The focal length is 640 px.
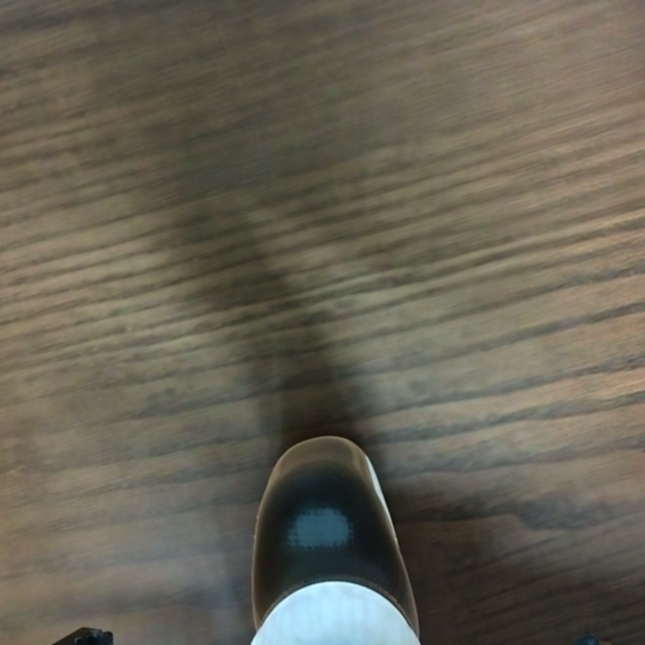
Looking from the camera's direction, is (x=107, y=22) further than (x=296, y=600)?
Yes

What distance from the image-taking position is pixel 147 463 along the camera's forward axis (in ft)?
0.669

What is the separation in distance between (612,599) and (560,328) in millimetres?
87

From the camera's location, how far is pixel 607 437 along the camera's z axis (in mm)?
202

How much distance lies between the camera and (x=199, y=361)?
204 millimetres

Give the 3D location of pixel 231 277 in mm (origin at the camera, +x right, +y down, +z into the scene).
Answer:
(-29, -14, 204)

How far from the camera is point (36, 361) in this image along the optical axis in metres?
0.205

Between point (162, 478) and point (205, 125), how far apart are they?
0.373ft

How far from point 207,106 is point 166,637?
6.69 inches

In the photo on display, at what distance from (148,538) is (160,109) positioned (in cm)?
13.7

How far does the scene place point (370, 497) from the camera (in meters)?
0.140

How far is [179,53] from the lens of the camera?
8.06 inches

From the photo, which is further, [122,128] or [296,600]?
[122,128]

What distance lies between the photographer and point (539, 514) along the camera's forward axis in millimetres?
202

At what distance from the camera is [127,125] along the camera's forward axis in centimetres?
20.5

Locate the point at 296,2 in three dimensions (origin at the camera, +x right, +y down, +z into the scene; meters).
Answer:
(-0.008, -0.102, 0.204)
